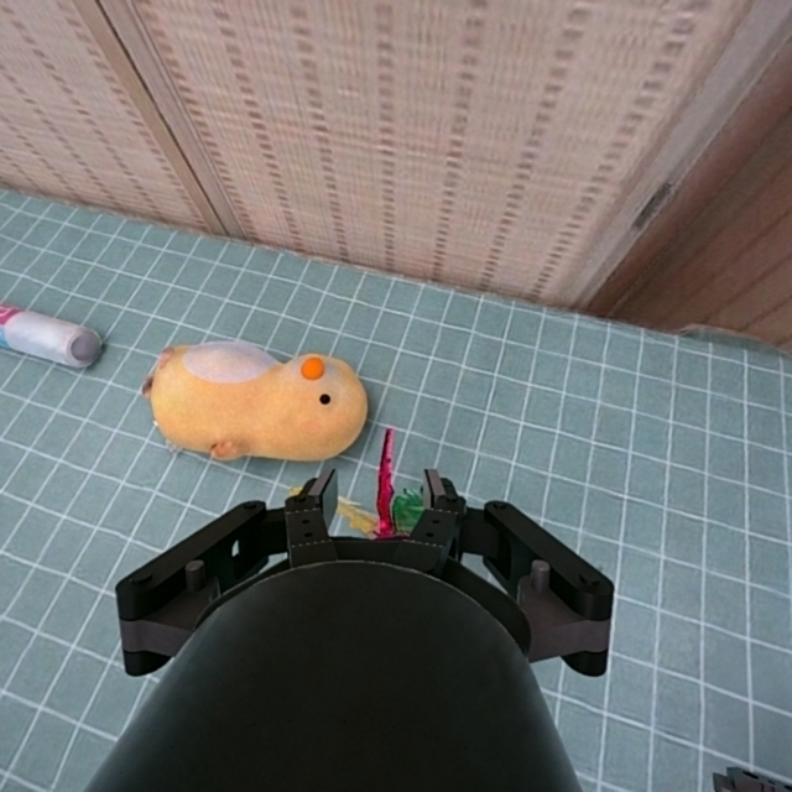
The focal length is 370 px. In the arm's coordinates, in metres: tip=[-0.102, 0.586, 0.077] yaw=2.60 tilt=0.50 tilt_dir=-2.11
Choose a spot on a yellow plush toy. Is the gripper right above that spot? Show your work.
Yellow plush toy: at (311, 407)
Where the gripper would land: (386, 506)
Offset right in the picture ≈ -0.066 m
Offset up in the picture ≈ 0.082 m
Picture right, in the arm's axes = (cos(yaw), sin(yaw)) = (cos(2.60), sin(2.60)) = (-0.857, 0.516)
Picture up, in the arm's axes = (-sin(yaw), cos(yaw)) = (-0.516, -0.857)
Move = offset right × picture right + offset up × picture up = -0.066 × (-0.857, 0.516) + 0.082 × (-0.516, -0.857) = (0.014, -0.104) m
Goal = tip + move = (-0.102, 0.586) + (0.014, -0.104) = (-0.088, 0.482) m
Distance to move = √(0.014² + (-0.104)²) = 0.105 m
Lined up (within 0.02 m)? 0.105 ≥ 0.02, so no
